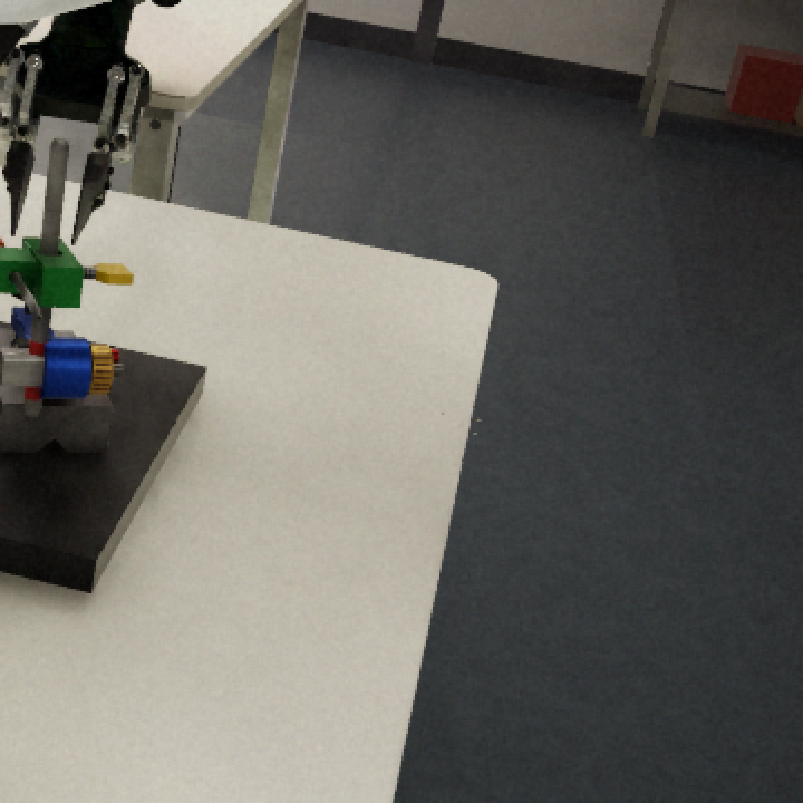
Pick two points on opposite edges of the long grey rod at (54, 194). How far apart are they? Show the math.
Actual size ≈ 6.3 cm
Edges: (48, 256), (60, 138)
Size in the image = √((60 − 48)² + (256 − 138)²) = 119 px
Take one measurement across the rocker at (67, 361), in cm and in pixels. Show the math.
Actual size ≈ 3.4 cm
Edges: (64, 398), (70, 337)
Size in the image = √((70 − 64)² + (398 − 337)²) = 61 px
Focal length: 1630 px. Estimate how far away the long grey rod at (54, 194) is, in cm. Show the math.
Distance from the camera = focal length × actual size / size in the image = 1630 × 6.3 / 119 = 86.3 cm
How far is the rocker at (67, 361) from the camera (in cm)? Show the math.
Distance from the camera = focal length × actual size / size in the image = 1630 × 3.4 / 61 = 90.9 cm
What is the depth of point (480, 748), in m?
2.034
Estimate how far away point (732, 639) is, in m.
2.385
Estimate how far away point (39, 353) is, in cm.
88.3
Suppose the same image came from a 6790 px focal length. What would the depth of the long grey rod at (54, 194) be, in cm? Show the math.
Distance from the camera = focal length × actual size / size in the image = 6790 × 6.3 / 119 = 359.5 cm
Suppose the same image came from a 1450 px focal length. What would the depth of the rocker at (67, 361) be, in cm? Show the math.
Distance from the camera = focal length × actual size / size in the image = 1450 × 3.4 / 61 = 80.8 cm
